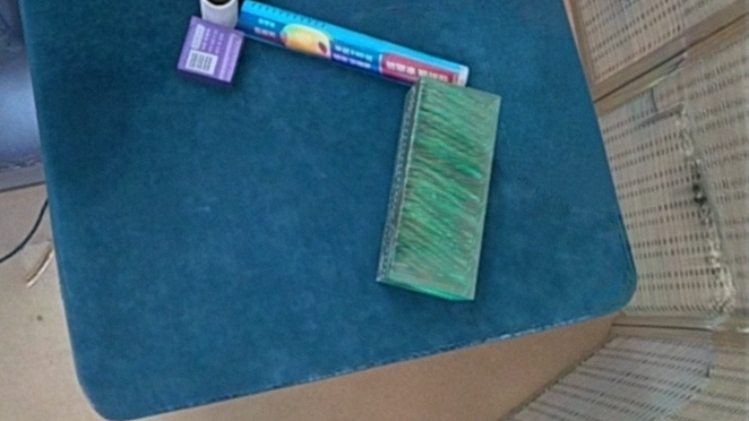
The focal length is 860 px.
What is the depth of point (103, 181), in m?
1.061
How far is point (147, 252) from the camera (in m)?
1.049
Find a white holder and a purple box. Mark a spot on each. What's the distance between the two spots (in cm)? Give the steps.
White holder: pixel (227, 16), depth ≈ 104.9 cm
Purple box: pixel (213, 59), depth ≈ 105.7 cm
Offset in the image plane ≈ 5.5 cm
Depth offset = 105.7 - 104.9 = 0.8 cm
Total distance = √(offset in the image plane² + depth offset²) = √(5.5² + 0.8²) = 5.6 cm
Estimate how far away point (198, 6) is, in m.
1.113
